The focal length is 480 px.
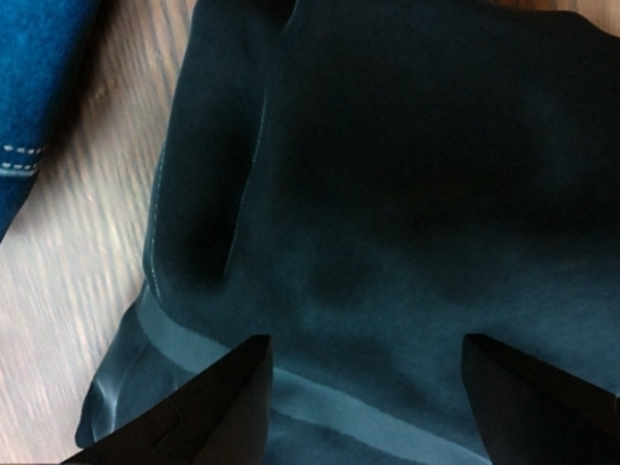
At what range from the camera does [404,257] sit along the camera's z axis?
0.472 feet

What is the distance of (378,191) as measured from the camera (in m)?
0.14

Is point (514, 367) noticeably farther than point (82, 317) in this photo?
No

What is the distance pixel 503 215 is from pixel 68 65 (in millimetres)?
134

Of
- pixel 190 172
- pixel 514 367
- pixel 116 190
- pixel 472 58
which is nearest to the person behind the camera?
pixel 514 367

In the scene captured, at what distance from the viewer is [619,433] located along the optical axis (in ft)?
0.20

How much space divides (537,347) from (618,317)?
0.94 inches

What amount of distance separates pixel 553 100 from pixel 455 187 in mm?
31

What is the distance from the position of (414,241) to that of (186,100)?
0.08 meters

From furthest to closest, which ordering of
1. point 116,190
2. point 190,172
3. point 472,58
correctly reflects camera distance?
point 116,190 → point 190,172 → point 472,58

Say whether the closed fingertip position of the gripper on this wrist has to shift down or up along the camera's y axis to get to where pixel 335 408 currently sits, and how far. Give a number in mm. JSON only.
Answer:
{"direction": "down", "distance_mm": 27}

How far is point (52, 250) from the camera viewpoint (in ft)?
0.59

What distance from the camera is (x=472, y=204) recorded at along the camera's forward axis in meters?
0.13

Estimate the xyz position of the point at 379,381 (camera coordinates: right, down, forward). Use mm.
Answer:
(21, 46, 148)

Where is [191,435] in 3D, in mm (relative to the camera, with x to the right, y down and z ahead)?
(-15, 26, 62)

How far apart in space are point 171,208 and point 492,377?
0.307ft

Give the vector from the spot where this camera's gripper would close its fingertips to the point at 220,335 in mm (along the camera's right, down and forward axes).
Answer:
(-39, 3, 35)

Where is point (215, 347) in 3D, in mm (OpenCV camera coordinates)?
(-28, 34, 143)

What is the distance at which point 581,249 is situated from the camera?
0.449ft

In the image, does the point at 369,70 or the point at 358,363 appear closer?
the point at 369,70

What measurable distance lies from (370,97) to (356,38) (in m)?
0.01

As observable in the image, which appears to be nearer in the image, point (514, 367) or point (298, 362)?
point (514, 367)

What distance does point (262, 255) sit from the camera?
0.14 metres

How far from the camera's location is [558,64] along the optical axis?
0.11 meters

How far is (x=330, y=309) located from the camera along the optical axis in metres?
0.14

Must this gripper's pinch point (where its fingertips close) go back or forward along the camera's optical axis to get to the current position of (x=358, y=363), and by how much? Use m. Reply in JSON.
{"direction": "forward", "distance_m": 0.039}

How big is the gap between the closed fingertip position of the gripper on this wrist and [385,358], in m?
0.04
